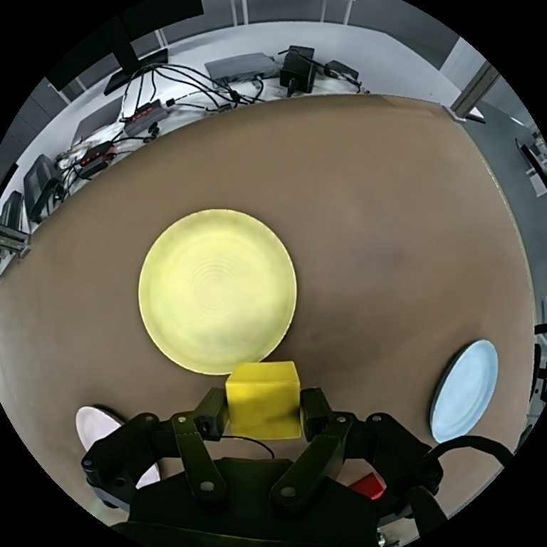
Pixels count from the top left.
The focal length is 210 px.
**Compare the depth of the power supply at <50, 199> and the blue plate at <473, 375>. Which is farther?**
The power supply

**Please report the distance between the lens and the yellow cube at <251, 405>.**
0.119 m

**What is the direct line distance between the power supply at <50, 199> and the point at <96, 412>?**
0.468 m

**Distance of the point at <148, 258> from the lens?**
0.221 m

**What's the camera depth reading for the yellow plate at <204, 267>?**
0.239 m

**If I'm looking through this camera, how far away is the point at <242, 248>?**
0.242 m

